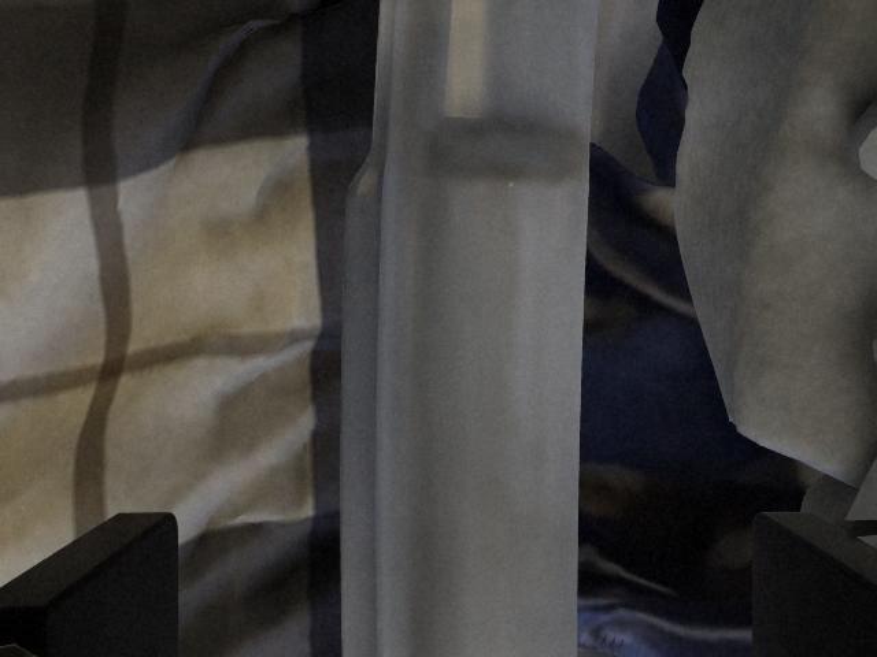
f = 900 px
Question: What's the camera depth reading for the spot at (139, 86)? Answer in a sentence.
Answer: From where the picture was taken, the spot at (139, 86) is about 304 millimetres away.

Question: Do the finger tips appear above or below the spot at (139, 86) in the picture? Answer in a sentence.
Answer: In the picture, the finger tips are below the spot at (139, 86).

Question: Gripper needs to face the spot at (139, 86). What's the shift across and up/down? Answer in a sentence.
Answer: To point right at the spot at (139, 86), I need to shift 104 millimetres to the left and 108 millimetres up.

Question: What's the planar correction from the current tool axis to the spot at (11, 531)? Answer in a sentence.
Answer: To center the spot at (11, 531) on the tool axis, the gripper moves 149 millimetres to the left and 43 millimetres down.

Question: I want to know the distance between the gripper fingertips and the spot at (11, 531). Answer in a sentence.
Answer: The separation between the fingertips and the spot at (11, 531) measures 242 millimetres.

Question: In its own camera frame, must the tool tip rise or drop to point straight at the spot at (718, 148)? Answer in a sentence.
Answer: From the wrist cam's viewpoint, getting the tool on the spot at (718, 148) means going up.

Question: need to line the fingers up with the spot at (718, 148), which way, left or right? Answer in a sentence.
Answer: Aligning the TCP with the spot at (718, 148) requires a shift to the right.

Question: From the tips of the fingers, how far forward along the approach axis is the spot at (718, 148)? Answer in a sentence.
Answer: The forward distance from the fingertips along the gripper's pointing direction to the spot at (718, 148) is 49 millimetres.

